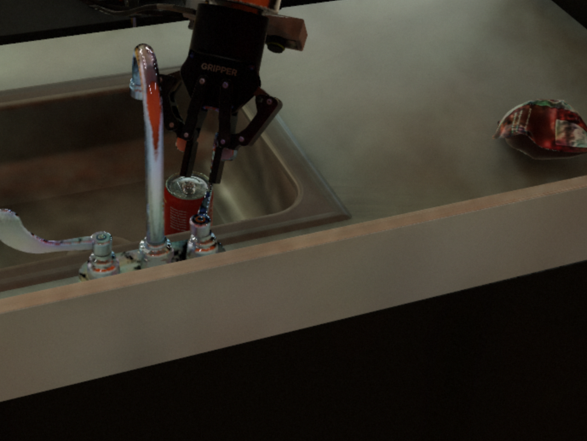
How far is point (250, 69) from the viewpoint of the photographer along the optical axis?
1.145 metres

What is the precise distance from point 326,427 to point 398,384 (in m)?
0.091

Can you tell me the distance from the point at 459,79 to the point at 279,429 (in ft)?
1.856

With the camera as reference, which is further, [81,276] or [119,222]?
[119,222]

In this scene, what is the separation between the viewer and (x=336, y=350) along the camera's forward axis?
1153 mm

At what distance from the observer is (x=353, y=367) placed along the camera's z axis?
1.181 meters

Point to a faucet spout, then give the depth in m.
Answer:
(142, 80), 1.013 m

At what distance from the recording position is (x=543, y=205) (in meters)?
1.147

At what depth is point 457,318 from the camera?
1.201 metres

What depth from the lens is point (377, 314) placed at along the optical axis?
1.145 meters

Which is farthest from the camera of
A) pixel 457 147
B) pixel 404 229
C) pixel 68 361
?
pixel 457 147

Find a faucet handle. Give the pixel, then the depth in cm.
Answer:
(102, 240), 108.8 cm

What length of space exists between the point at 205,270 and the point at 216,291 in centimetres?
3.0

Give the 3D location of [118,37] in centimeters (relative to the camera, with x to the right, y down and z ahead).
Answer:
(-23.6, -24.6, 153.0)

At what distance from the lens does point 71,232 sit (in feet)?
4.533

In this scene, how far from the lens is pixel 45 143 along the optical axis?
4.690ft

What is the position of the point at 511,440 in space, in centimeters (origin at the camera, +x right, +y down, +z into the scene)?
(26.7, 26.9, 139.0)

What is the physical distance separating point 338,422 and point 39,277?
35.6cm
